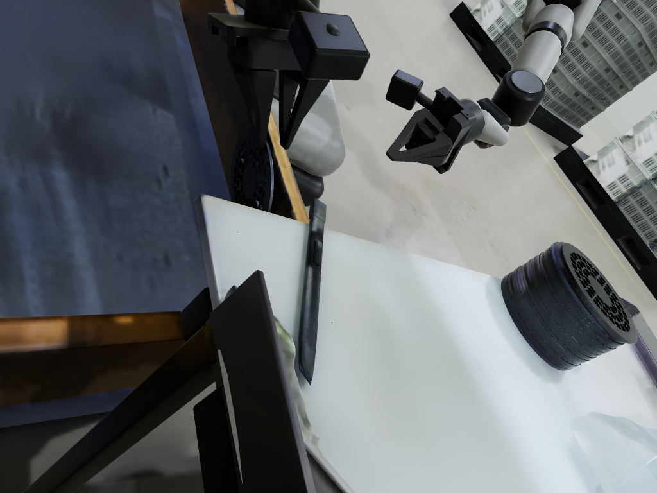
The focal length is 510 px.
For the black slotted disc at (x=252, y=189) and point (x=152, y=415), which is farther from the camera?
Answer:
black slotted disc at (x=252, y=189)
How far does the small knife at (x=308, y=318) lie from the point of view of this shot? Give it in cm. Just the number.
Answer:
25.7
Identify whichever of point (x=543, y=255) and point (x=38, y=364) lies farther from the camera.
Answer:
point (x=543, y=255)
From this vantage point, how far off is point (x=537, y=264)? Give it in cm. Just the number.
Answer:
44.0
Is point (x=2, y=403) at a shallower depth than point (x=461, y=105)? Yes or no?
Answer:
Yes.
